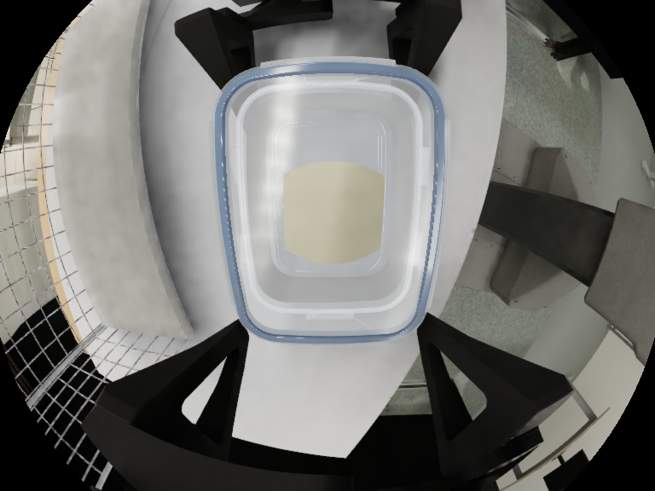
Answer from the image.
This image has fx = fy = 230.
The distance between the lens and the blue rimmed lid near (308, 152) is eight centimetres.
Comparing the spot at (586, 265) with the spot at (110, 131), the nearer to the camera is the spot at (110, 131).
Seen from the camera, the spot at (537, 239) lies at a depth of thirty-two centimetres.
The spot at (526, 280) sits forty-six centimetres from the camera.
